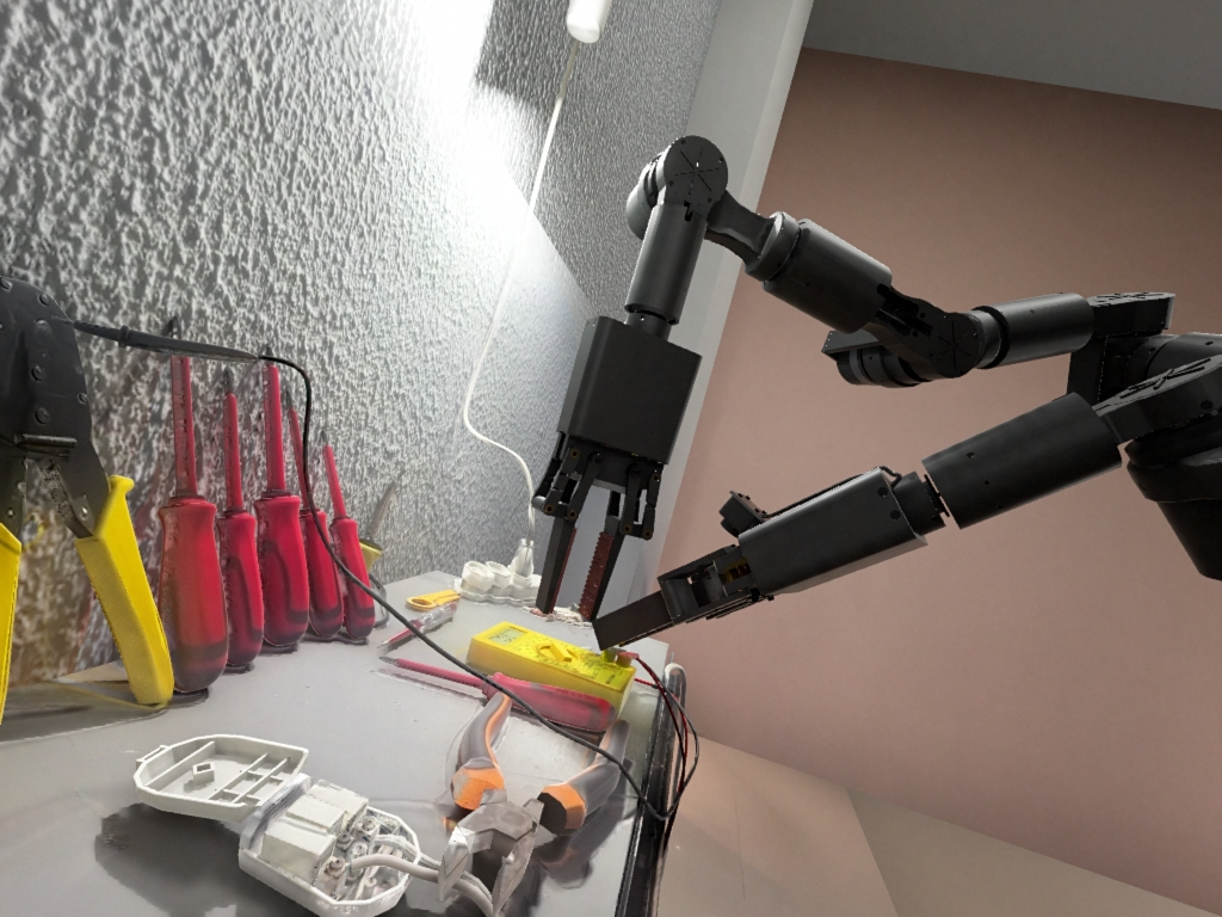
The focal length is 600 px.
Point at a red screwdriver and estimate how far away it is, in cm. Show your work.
Pixel: (236, 549)
Edges: (224, 392), (247, 662)
Size in the image = sqrt((247 - 224)^2 + (662 - 392)^2) = 271 px
True size: about 16.9 cm
Distance = focal length * true size / size in the image = 600 * 16.9 / 271 = 37.4 cm
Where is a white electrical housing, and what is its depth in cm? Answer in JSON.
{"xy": [201, 776], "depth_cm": 23.2}
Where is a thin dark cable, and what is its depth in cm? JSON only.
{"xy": [419, 633], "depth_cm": 31.4}
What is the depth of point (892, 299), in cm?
59.1
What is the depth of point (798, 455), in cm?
222.1
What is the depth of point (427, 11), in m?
0.49
